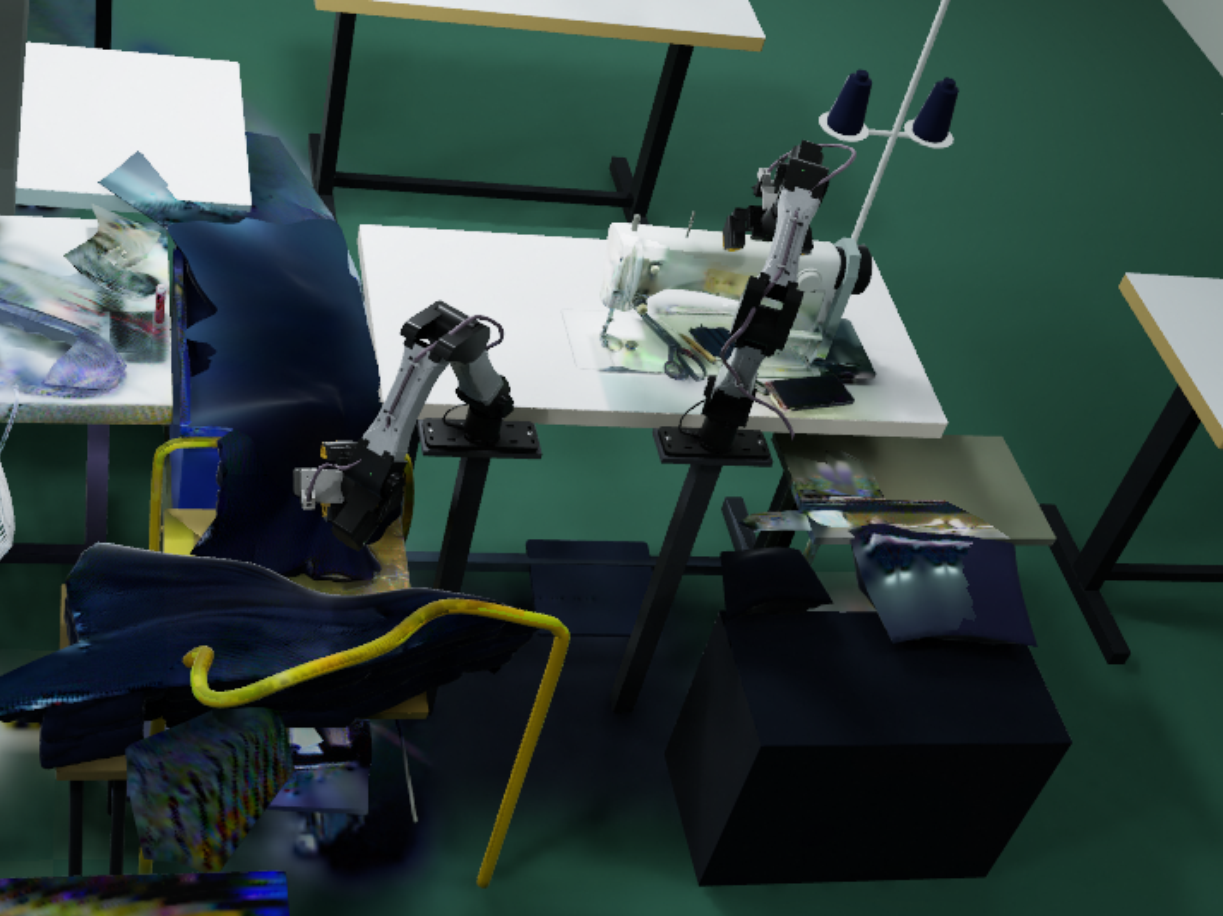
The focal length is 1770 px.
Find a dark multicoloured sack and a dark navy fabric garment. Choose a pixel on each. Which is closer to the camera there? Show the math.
Dark multicoloured sack: pixel (178, 807), depth ≈ 255.5 cm
Dark navy fabric garment: pixel (288, 326), depth ≈ 320.0 cm
Compare the depths: 255.5 < 320.0
Closer: dark multicoloured sack
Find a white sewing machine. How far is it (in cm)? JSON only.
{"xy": [648, 254], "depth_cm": 317.0}
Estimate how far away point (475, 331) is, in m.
2.69
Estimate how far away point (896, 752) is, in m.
3.19
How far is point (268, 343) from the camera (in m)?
3.18
